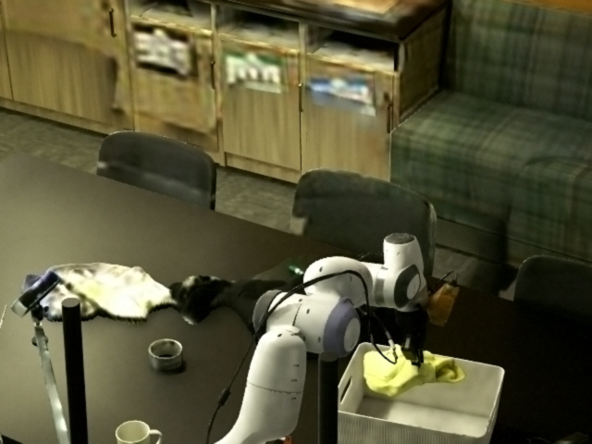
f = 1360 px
What depth does the camera see pixel column 172, row 141 at?
~472cm

How far is the cloth near column 93, row 279 to pixel column 200, row 356?
~47cm

Pixel column 200, row 356 — depth?
~376cm

Estimate the camera's range to the cloth near column 93, row 279.
~402cm

Answer this for the image: pixel column 379, row 265 closer to the camera than pixel column 498, row 298? Return a boolean.
true

What's the depth to pixel column 395, row 285?
~299cm

How far from the camera would you say pixel column 26, row 188 is?
~458cm

